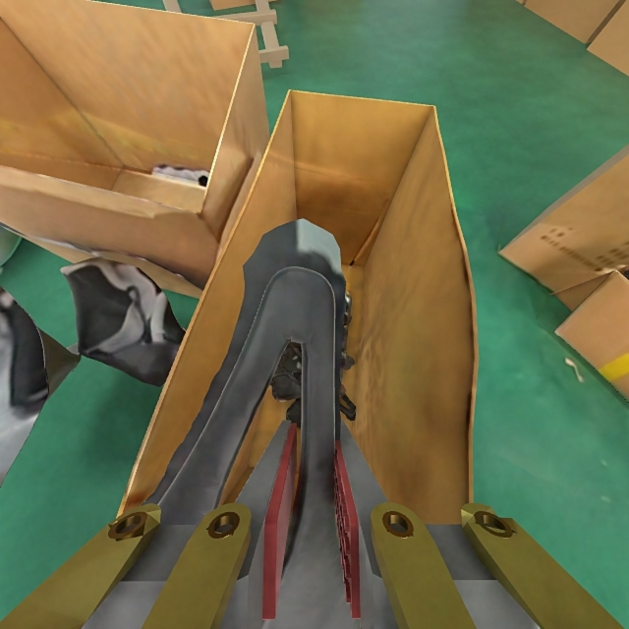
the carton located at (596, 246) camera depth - 65.9 centimetres
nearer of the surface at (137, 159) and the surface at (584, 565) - the surface at (584, 565)
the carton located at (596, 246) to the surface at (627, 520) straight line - 83.9 centimetres
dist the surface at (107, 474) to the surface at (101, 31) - 135.2 centimetres
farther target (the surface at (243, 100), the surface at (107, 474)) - the surface at (107, 474)
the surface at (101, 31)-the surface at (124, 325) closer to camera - the surface at (124, 325)
